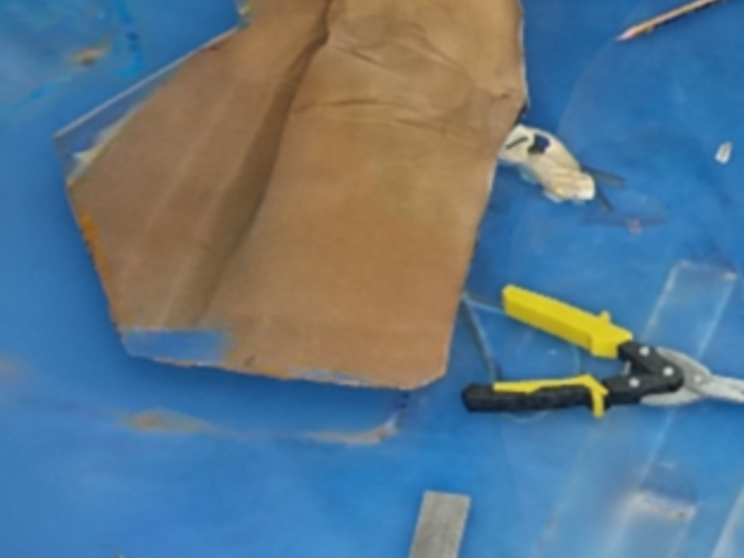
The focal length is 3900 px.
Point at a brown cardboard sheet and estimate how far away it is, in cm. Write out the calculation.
Pixel: (286, 214)
Opposite edges: (104, 103), (506, 141)
Size in the image = √((506 - 104)² + (141 - 103)²) = 404 px
Actual size ≈ 36.0 cm
Distance = focal length · actual size / size in the image = 3900 · 36.0 / 404 = 347.5 cm
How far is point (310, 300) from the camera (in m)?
3.318
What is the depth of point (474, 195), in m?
3.412
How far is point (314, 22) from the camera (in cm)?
351.3
